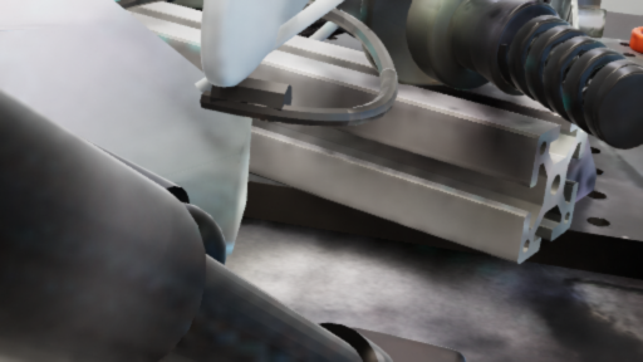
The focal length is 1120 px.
1. please estimate depth for the spot at pixel x=374, y=293
In millimeters, please.
roughly 335 millimetres
2. From the camera's point of view, is the spot at pixel x=486, y=216 or the spot at pixel x=329, y=52 farther away?
the spot at pixel x=329, y=52
3. Which object has the greater depth, the spot at pixel x=594, y=355 or the spot at pixel x=21, y=169?
the spot at pixel x=594, y=355
4. Is the camera more than 600 millimetres away from the spot at pixel x=318, y=86? Yes or no?
no
5. How far away from the viewer does the spot at pixel x=480, y=287 sit, in millimeters?
roughly 346 millimetres
